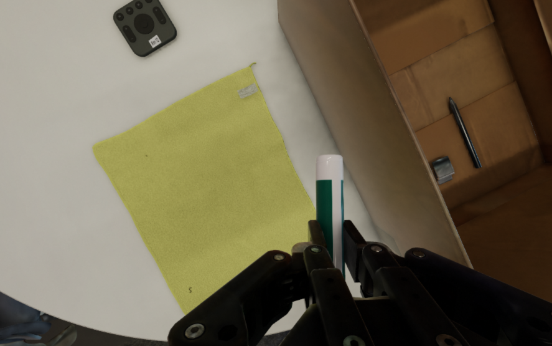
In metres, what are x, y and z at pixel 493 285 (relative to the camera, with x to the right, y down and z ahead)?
(0.082, 0.042, 0.089)

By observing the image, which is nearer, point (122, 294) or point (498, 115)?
point (498, 115)

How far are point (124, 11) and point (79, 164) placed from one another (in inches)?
11.00

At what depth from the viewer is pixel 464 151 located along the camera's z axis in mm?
459

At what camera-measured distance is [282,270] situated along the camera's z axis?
0.108 metres

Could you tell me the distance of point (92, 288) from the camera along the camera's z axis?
1.650 feet

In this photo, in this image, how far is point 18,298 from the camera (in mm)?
507

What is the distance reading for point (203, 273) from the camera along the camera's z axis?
493 millimetres

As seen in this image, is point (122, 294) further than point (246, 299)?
Yes

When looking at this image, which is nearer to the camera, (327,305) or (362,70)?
(327,305)

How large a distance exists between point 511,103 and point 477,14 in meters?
0.174

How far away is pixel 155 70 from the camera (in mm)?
472

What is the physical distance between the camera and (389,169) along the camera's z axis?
0.930 ft

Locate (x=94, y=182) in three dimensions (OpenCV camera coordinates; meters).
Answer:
(-0.332, 0.017, 0.488)

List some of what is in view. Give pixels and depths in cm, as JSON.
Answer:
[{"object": "writing utensil", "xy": [472, 155], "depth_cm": 45.2}, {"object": "small remote", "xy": [137, 15], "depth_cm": 45.5}, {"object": "metal bracket", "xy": [440, 166], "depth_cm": 45.0}]

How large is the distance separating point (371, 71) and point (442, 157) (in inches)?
13.23

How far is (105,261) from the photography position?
0.499 m

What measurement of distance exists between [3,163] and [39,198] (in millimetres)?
86
